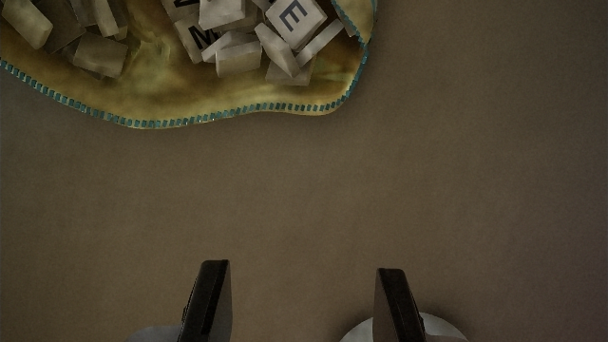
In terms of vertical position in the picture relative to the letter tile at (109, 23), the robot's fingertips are further down.
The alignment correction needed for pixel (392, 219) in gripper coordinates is 0.046 metres right and 0.038 metres down.
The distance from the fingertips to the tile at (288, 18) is 0.115 metres.
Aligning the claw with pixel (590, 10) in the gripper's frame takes 0.128 metres right and 0.062 metres up.
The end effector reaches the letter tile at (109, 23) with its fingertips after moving 0.074 metres left, 0.060 metres up and 0.095 metres forward.
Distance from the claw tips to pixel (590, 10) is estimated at 0.191 metres.
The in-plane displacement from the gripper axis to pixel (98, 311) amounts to 0.107 metres left and 0.091 metres down.
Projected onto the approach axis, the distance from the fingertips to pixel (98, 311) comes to 0.126 metres.
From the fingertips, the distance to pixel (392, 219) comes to 0.139 metres.
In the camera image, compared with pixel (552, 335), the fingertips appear higher.
